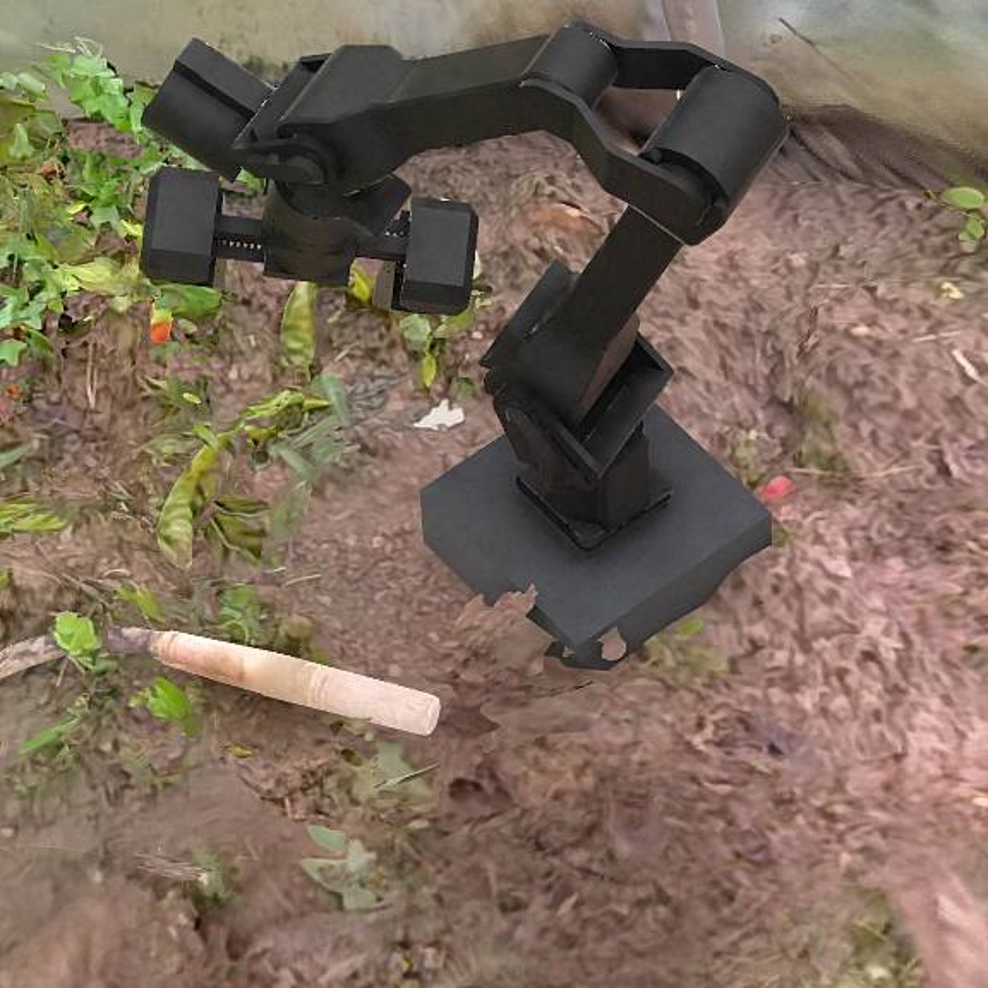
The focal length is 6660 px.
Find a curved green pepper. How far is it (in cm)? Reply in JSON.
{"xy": [206, 475], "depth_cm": 381.2}
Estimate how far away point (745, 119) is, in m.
3.394
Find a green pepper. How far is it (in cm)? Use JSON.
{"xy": [297, 316], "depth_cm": 385.4}
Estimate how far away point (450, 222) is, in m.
3.733
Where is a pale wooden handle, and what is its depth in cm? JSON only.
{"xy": [289, 674], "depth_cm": 370.8}
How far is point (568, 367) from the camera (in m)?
3.595
